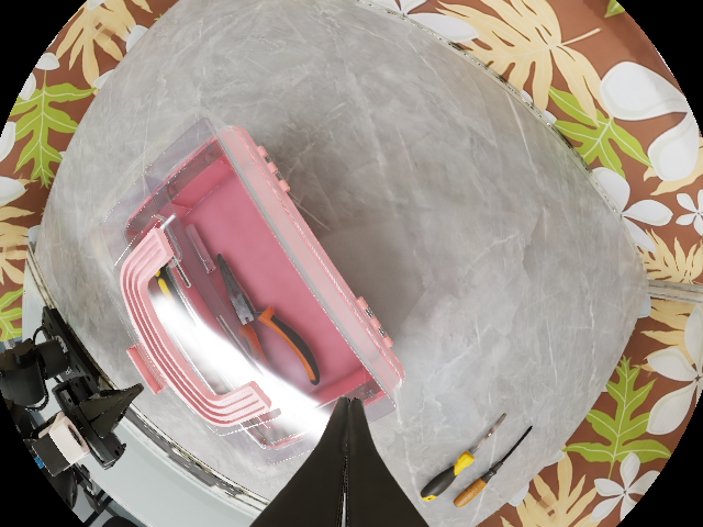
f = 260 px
From where the picture was taken, the spot at 550,237 is about 259 mm away.
The depth of the pink tool box at 229,275 is 127 mm.
The spot at 604,200 appears at a camera distance of 258 mm.
Between the spot at 278,480 and the spot at 116,415, the nearer to the camera turns out to be the spot at 116,415.
From where the picture was taken, the spot at 319,194 is about 252 mm away.
The estimated depth of the spot at 327,204 from the camera is 253 mm.
